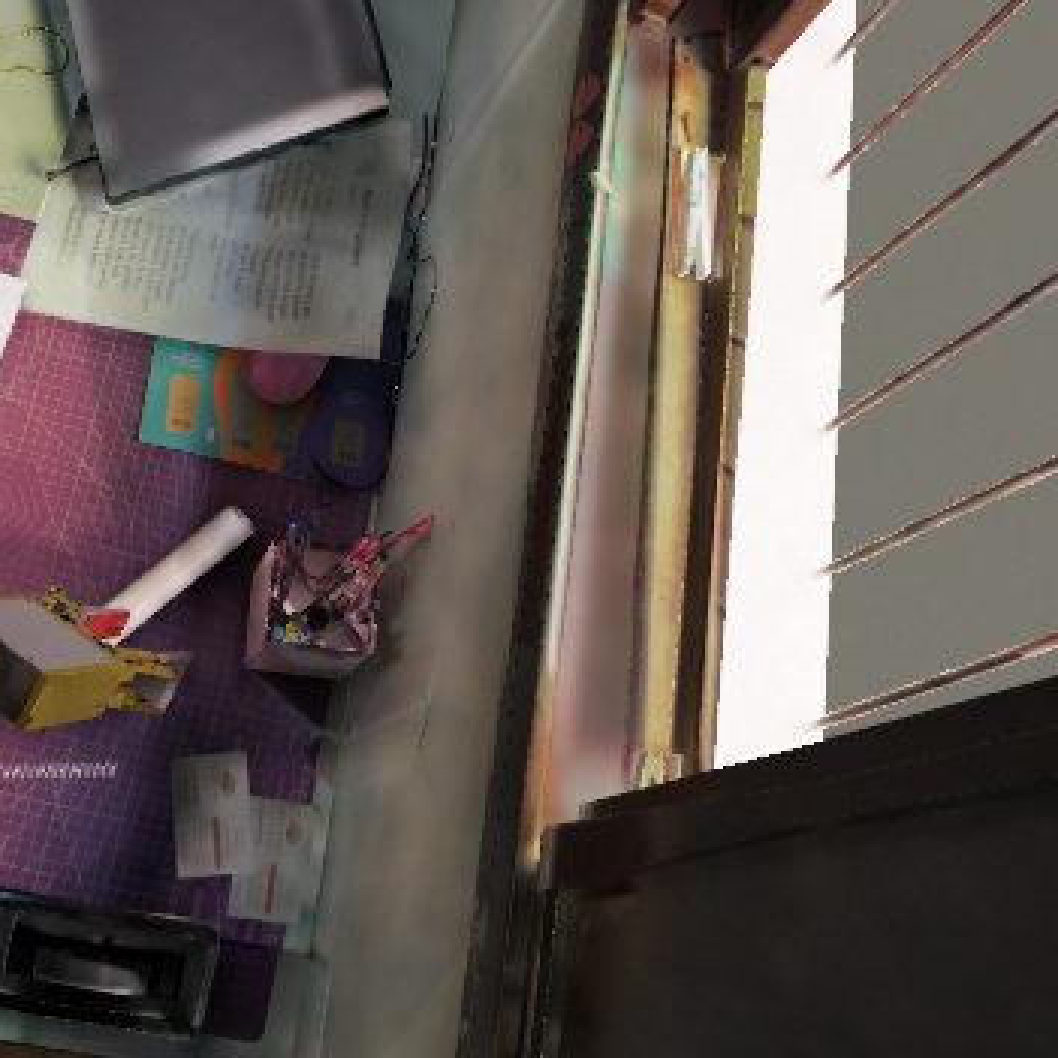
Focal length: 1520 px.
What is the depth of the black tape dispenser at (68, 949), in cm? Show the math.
Actual size ≈ 7.9 cm
Opposite edges: (56, 1018), (77, 901)
Size in pixels = √((77 − 56)² + (1018 − 901)²) = 119 px
Depth = focal length × actual size / size in pixels = 1520 × 7.9 / 119 = 100.9 cm
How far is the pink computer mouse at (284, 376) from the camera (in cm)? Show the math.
Actual size ≈ 5.7 cm
Opposite edges: (247, 374), (316, 379)
Size in pixels = √((316 − 247)² + (379 − 374)²) = 69 px
Depth = focal length × actual size / size in pixels = 1520 × 5.7 / 69 = 125.6 cm
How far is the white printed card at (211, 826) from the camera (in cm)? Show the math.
Actual size ≈ 9.0 cm
Opposite edges: (207, 753), (215, 873)
Size in pixels = √((215 − 207)² + (873 − 753)²) = 120 px
Depth = focal length × actual size / size in pixels = 1520 × 9.0 / 120 = 114.0 cm
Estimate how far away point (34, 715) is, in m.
0.923
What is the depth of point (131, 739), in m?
1.164
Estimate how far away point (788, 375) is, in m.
1.030
